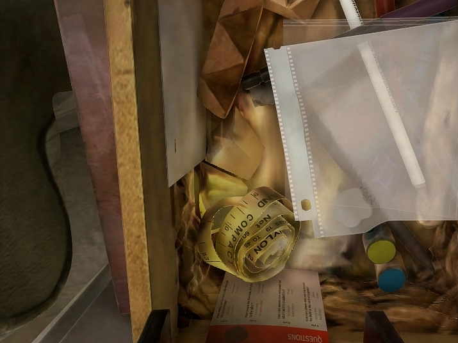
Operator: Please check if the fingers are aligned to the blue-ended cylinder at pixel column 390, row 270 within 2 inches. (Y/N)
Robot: N
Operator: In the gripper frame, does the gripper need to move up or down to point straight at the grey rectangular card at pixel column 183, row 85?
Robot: Move the gripper up.
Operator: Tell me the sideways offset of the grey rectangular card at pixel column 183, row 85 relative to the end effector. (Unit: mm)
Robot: Close to 43 millimeters to the left.
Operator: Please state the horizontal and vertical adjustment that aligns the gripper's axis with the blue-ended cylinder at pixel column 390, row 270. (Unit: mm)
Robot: Move the gripper 85 millimeters to the right and 19 millimeters down.
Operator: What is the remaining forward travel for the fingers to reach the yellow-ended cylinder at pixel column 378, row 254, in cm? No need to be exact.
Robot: That'd be 10 centimeters.
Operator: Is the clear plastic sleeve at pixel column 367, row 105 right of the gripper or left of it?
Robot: Hmm, right.
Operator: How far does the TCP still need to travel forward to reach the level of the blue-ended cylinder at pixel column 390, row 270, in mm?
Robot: Close to 92 millimeters.
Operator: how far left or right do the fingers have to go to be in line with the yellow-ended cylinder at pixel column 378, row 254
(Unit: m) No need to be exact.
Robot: Probably 0.08 meters to the right.
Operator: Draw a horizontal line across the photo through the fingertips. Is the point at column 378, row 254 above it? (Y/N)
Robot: Y.
